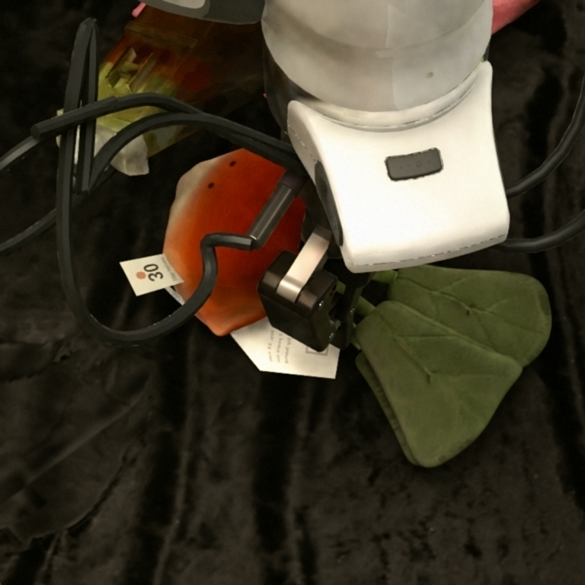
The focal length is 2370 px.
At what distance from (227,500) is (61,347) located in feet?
0.366

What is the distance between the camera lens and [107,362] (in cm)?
111.9

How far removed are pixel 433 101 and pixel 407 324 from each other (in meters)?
0.214

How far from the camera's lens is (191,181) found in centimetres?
111.6

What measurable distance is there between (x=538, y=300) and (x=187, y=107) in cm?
27.6

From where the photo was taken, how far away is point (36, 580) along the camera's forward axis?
3.489 feet

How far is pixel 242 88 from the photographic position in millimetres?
944

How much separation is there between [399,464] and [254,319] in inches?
3.74

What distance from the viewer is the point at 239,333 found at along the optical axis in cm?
112.2

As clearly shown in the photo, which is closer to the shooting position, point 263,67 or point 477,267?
point 263,67

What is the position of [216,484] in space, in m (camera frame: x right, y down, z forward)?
(-0.035, 0.088, 1.090)

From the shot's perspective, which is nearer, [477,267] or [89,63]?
[89,63]

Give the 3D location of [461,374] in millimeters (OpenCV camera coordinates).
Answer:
(77, 37, 1071)

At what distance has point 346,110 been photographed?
882mm

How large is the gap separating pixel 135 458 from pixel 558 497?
0.196m

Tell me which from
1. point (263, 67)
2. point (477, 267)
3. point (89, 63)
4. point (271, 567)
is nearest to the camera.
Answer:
point (89, 63)

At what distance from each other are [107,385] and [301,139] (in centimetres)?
25.1

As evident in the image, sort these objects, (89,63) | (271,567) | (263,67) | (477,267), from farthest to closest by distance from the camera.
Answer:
(477,267) → (271,567) → (263,67) → (89,63)

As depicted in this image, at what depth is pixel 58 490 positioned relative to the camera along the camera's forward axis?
1.092 meters

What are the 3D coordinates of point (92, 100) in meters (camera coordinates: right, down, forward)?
(-0.073, -0.070, 0.861)

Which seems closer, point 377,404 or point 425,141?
point 425,141

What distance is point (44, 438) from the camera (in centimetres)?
110.5

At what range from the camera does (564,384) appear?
111.2 cm
